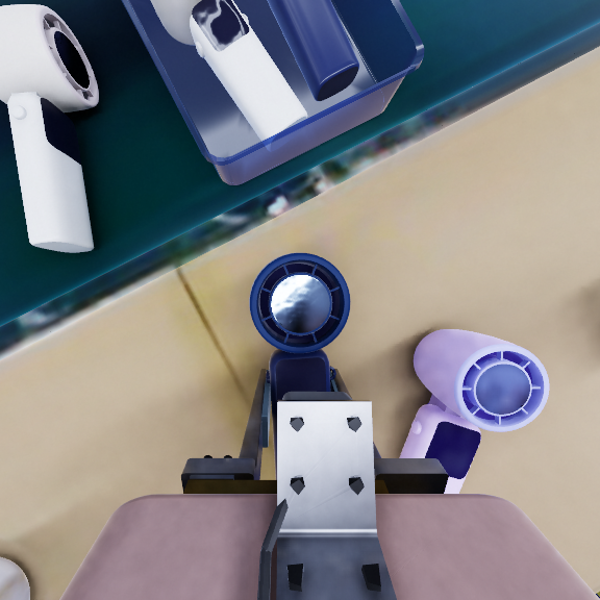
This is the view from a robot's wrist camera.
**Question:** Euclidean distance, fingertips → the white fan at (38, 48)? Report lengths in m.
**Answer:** Estimated at 0.278 m.

